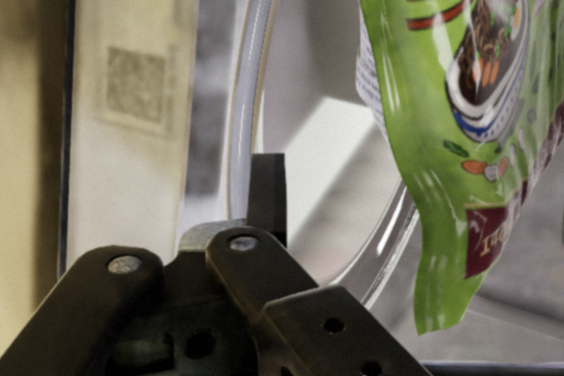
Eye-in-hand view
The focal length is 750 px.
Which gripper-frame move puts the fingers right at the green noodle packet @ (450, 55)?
Right 1.5 cm, up 1.8 cm, forward 4.5 cm

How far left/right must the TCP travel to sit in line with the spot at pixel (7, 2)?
Left 9.7 cm

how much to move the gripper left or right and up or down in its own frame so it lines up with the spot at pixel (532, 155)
Right 5.8 cm, down 3.1 cm

